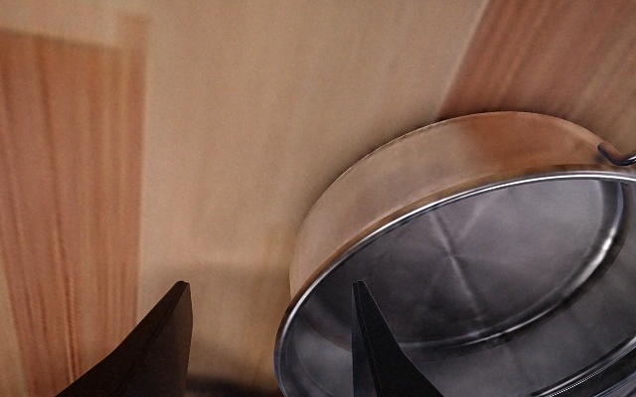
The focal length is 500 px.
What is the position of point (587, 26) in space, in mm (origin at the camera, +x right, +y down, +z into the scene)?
(53, -34, 98)

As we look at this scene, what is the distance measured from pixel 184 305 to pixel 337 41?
6.6cm

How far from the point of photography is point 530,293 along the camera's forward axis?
14.9 cm

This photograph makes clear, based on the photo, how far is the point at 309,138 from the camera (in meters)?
0.107

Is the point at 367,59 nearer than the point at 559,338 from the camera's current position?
Yes

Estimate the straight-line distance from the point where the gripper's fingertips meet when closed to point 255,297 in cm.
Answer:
2.0

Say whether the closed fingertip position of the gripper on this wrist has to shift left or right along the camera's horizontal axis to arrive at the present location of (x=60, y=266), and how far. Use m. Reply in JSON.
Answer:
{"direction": "left", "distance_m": 0.052}

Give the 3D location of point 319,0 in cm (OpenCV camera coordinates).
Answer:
(0.0, -3.5, 8.9)

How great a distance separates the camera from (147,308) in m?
0.136

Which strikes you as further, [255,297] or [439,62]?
[255,297]

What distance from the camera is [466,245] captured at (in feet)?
0.435

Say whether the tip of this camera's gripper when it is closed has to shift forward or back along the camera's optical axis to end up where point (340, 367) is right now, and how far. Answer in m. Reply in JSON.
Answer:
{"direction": "forward", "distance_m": 0.022}

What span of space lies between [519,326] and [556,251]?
0.031 meters

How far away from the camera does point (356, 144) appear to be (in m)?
0.109

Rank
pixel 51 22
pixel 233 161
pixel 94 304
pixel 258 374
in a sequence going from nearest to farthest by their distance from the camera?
pixel 51 22 < pixel 233 161 < pixel 94 304 < pixel 258 374

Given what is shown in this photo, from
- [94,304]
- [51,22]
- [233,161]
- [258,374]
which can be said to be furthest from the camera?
[258,374]

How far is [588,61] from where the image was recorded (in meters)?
0.103

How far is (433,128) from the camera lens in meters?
0.102

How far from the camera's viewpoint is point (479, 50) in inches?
3.87

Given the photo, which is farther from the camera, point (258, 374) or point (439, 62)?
point (258, 374)

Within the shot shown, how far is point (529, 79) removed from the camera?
104mm

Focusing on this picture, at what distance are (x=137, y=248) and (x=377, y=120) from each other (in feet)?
0.215

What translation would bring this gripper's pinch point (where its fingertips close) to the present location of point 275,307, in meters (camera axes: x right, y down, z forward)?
(-0.001, 0.006, 0.023)

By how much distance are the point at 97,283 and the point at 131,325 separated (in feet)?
0.062

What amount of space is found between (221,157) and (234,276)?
0.039m

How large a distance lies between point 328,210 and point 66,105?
0.182 feet

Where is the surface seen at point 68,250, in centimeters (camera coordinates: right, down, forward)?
(-6.0, 1.3, 11.9)
